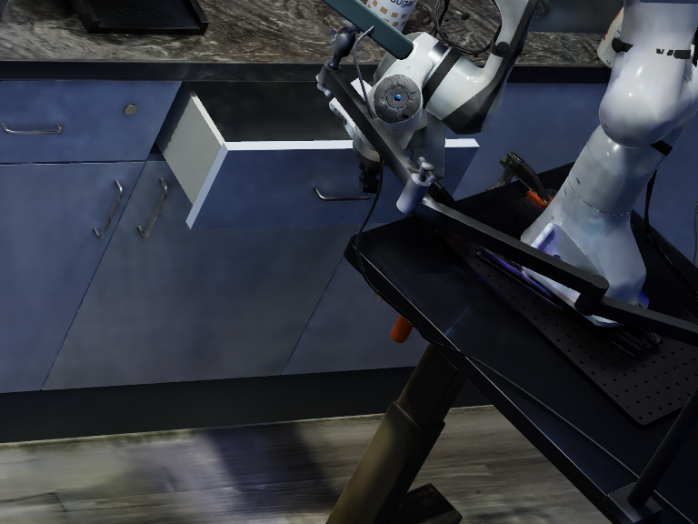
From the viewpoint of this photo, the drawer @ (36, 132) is 14.0 feet away.
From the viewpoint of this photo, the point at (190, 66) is 14.2 feet away.
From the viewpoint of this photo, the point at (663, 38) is 13.3 feet away.
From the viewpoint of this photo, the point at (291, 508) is 16.4 feet away.
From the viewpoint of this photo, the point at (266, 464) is 16.6 feet away.
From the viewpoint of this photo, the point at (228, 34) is 14.5 feet away.
